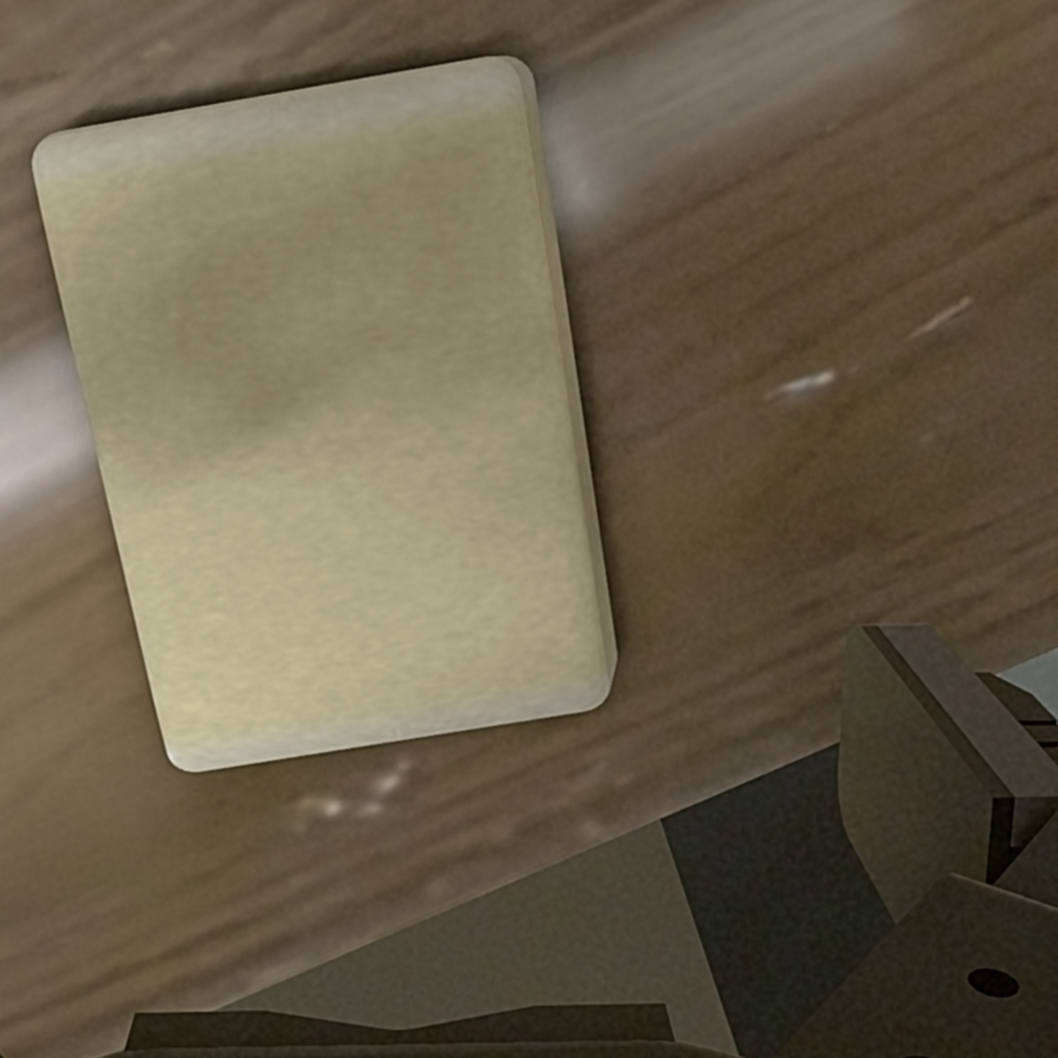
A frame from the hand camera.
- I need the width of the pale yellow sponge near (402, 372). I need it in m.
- The pale yellow sponge near (402, 372) is roughly 0.073 m across.
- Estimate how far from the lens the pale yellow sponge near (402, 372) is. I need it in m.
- From the viewpoint of this photo, the pale yellow sponge near (402, 372) is 0.221 m away.
